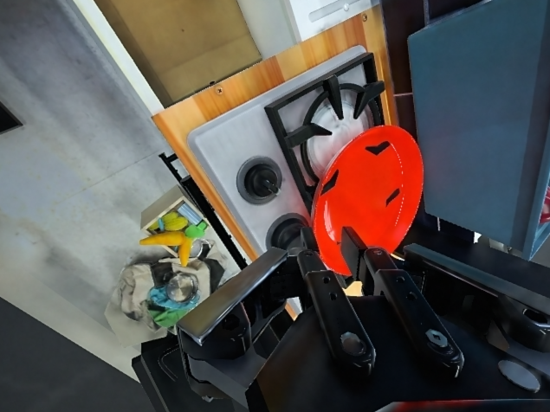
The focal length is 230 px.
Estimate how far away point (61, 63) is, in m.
0.537
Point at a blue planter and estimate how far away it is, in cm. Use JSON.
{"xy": [523, 85], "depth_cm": 17.6}
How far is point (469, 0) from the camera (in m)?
0.200
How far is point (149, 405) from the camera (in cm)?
89.7
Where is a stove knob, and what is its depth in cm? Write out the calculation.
Position in the image: (254, 181)
Opposite edges: (256, 164), (265, 197)
Span in pixels = √((265 - 256)² + (197 - 164)²) = 34 px
Physical span ≈ 3.2 cm
Distance from the camera = focal length · physical span / span in pixels = 230 · 3.2 / 34 = 21.6 cm
